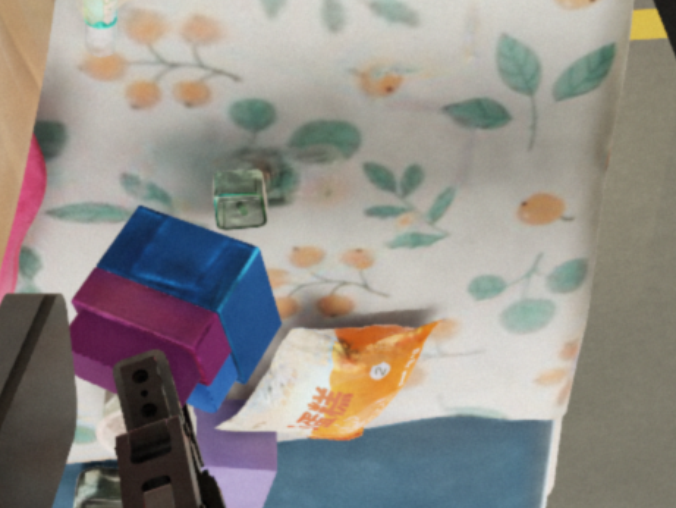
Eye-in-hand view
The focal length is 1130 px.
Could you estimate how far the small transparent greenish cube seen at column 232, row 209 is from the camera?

55.0 centimetres

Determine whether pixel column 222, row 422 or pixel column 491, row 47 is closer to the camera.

pixel column 491, row 47

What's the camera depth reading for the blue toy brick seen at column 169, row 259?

48.2 centimetres

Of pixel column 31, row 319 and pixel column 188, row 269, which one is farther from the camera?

pixel column 188, row 269

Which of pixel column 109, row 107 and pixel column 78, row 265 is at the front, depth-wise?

pixel column 109, row 107

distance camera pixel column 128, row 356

45.8 centimetres

